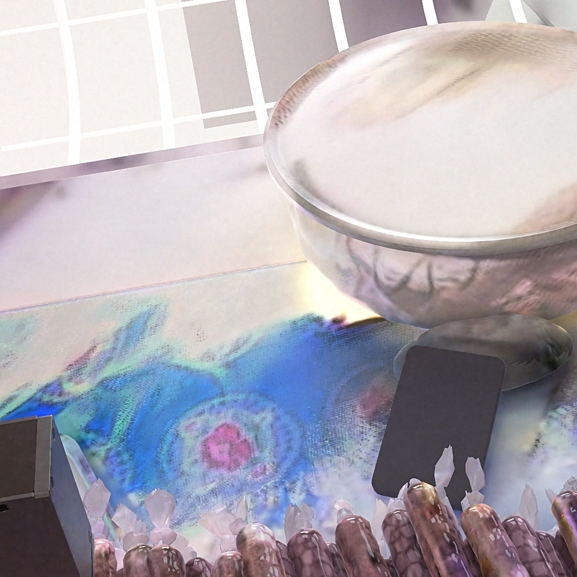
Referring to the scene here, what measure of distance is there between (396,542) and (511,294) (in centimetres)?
27.5

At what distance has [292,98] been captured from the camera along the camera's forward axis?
1000 millimetres

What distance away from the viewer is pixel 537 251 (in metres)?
0.852

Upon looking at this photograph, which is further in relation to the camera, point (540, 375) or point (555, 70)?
point (555, 70)

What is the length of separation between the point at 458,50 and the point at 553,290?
255mm

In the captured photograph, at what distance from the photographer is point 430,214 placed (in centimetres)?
85.1

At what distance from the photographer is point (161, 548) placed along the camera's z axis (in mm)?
619

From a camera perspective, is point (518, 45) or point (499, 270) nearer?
point (499, 270)

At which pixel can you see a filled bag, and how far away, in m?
[256, 556], 0.608 m

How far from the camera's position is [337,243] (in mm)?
911

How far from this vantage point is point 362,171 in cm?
89.5

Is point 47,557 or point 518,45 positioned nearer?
point 47,557

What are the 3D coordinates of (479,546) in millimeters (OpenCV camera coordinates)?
(102, 138, 627)

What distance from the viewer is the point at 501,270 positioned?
856mm

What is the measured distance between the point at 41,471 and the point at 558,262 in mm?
506

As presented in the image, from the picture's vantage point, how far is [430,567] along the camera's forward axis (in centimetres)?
62.3

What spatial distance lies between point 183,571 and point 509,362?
32.9cm

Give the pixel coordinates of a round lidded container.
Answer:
[466,153]

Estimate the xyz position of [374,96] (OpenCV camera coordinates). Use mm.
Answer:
(72, -159, 972)
